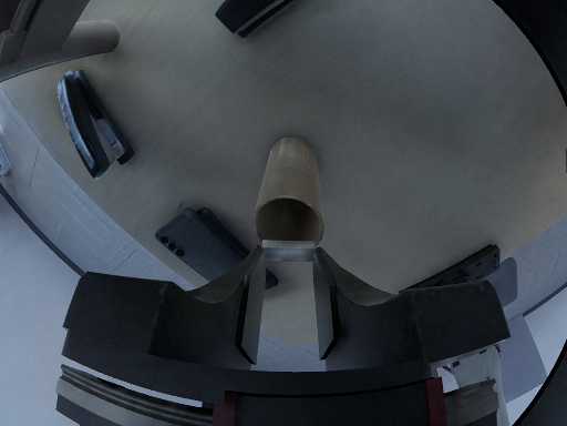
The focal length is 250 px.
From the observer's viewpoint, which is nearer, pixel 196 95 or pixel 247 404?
pixel 247 404

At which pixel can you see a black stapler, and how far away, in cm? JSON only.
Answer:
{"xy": [83, 121], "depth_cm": 17.9}

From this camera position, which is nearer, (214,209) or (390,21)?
(390,21)

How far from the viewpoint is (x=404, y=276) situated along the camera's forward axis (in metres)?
0.350

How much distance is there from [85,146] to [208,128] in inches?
5.12

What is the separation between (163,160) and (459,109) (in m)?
0.325

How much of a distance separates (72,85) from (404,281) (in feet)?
1.688

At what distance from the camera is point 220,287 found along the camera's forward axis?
0.270ft

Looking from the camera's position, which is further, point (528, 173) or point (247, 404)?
point (528, 173)

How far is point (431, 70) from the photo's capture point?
178 mm

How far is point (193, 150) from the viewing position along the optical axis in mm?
244

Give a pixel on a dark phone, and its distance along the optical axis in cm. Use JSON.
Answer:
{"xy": [219, 224], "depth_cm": 29.1}

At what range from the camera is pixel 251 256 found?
12.2 cm

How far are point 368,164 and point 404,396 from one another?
24.4 cm

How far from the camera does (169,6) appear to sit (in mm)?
154

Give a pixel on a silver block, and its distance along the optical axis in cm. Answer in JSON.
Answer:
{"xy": [300, 251], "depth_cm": 13.9}

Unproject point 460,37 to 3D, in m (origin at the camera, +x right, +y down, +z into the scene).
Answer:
(0.169, -0.168, 0.151)

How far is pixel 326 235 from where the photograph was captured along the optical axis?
1.001 ft

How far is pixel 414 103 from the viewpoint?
0.201 meters

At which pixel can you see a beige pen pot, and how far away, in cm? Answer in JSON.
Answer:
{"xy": [300, 205], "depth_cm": 22.2}

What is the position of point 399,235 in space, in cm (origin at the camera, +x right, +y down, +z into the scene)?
(15.2, 3.0, 30.0)
